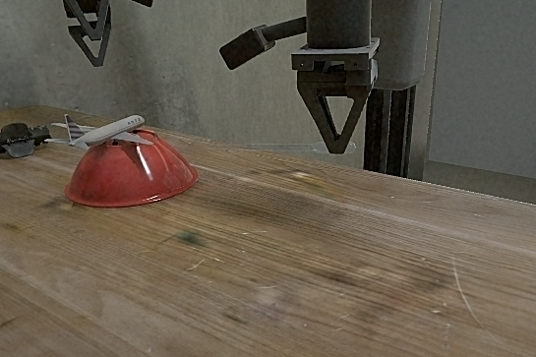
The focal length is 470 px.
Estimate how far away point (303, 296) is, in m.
0.363
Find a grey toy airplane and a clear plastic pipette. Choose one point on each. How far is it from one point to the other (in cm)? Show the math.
Grey toy airplane: at (120, 132), depth: about 55.3 cm
Clear plastic pipette: at (297, 148), depth: about 48.0 cm
Offset across the image: about 20.6 cm
Depth offset = 55.3 - 48.0 = 7.3 cm
Total distance = sqrt(offset across the image^2 + depth offset^2) = sqrt(20.6^2 + 7.3^2) = 21.9 cm
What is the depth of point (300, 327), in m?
0.330
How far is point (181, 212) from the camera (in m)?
0.511
